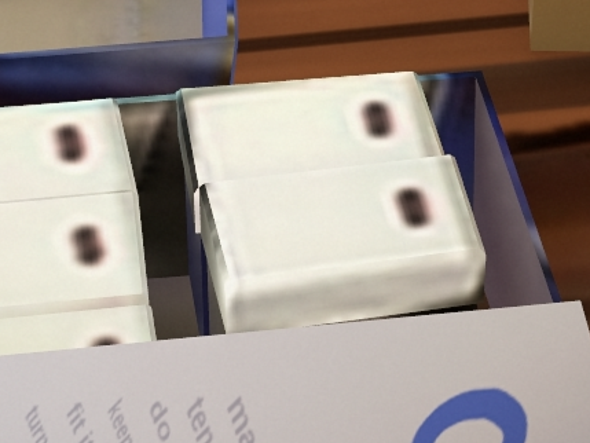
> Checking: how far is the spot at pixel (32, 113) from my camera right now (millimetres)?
Approx. 441 mm.
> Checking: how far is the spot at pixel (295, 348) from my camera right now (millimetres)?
Approx. 327 mm.
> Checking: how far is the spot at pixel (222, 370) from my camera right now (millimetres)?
Approx. 327 mm.
